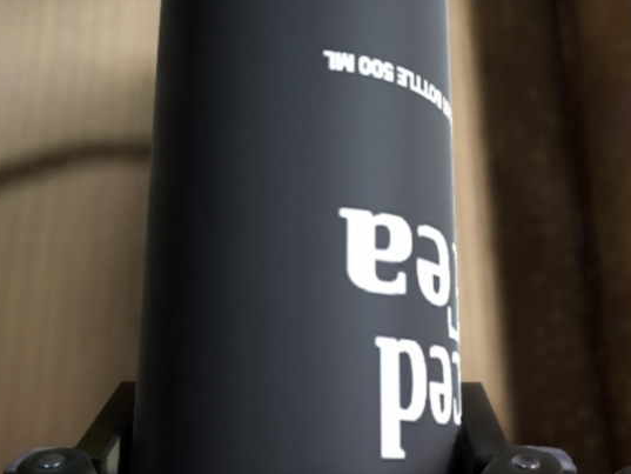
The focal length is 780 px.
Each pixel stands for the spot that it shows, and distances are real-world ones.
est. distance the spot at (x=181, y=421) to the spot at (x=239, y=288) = 26 millimetres
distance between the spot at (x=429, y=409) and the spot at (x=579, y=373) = 79 millimetres
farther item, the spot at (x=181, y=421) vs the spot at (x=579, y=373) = the spot at (x=579, y=373)
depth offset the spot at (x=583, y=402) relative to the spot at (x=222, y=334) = 63 millimetres
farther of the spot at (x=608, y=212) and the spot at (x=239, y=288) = the spot at (x=608, y=212)
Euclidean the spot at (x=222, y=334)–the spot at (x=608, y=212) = 116 millimetres
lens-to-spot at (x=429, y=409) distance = 142 millimetres
